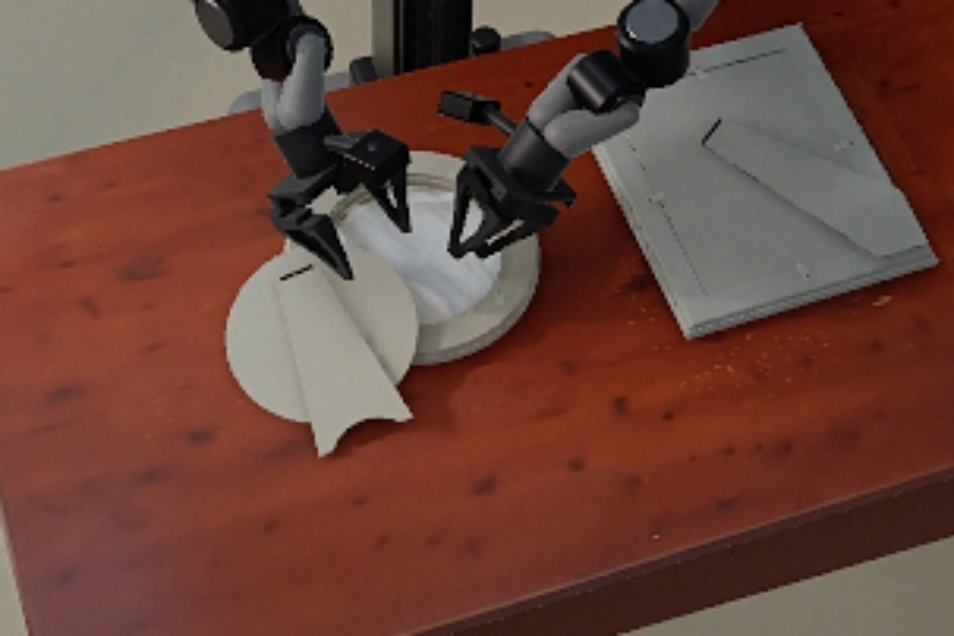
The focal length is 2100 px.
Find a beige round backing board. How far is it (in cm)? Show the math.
Position in the image: (325, 379)
Endpoints: (239, 382), (415, 306)
Span in the image = √((415 - 239)² + (382 - 306)²) = 192 px
Actual span ≈ 17.2 cm
Distance from the camera = focal length × actual span / span in the image = 2100 × 17.2 / 192 = 188.1 cm
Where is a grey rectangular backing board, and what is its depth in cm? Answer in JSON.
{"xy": [763, 127], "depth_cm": 208.3}
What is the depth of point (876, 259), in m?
2.003
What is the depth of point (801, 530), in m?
2.108
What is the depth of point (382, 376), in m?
1.877
